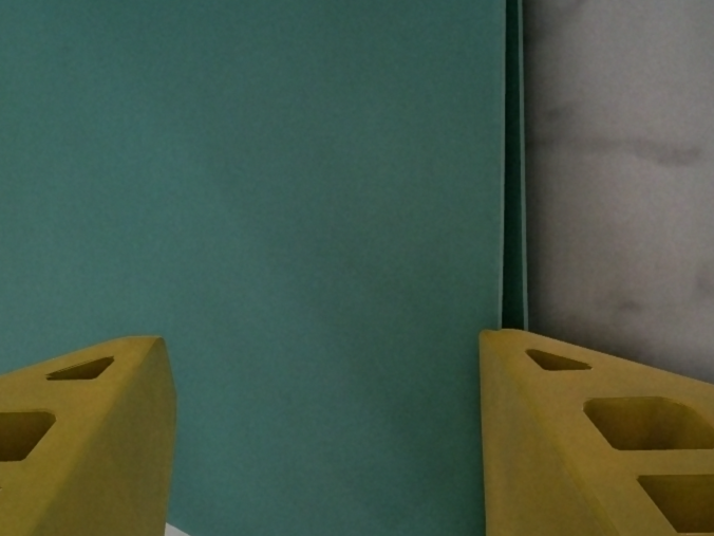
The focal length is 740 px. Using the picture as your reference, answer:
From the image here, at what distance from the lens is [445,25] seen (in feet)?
0.292

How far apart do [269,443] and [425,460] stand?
30 mm

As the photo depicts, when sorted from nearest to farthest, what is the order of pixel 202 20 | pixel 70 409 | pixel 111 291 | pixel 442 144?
pixel 70 409 → pixel 442 144 → pixel 202 20 → pixel 111 291

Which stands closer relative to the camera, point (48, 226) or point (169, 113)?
point (169, 113)

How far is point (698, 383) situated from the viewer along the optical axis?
75 mm

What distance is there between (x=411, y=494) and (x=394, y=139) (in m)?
0.047

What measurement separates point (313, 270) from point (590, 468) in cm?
5.6

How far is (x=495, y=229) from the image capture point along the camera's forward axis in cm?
8.8

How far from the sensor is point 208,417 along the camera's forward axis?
0.127m

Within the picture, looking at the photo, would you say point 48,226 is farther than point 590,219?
Yes

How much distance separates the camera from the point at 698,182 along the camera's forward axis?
0.082 meters

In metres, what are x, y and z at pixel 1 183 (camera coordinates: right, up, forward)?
(-0.082, 0.019, 0.169)

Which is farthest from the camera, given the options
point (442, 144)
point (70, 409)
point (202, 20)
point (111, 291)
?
point (111, 291)

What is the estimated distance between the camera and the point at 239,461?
122mm

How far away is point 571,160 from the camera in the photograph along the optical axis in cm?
9.2

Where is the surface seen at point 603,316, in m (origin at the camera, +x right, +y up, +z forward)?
(0.031, -0.006, 0.093)

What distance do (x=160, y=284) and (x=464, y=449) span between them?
66mm

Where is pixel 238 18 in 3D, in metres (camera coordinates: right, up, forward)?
(-0.018, 0.037, 0.111)

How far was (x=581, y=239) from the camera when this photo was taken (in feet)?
0.306

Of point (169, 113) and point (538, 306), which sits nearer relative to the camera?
point (538, 306)

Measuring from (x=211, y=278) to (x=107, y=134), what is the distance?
38mm

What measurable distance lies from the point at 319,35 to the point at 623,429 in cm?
6.3

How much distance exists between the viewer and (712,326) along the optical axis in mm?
84
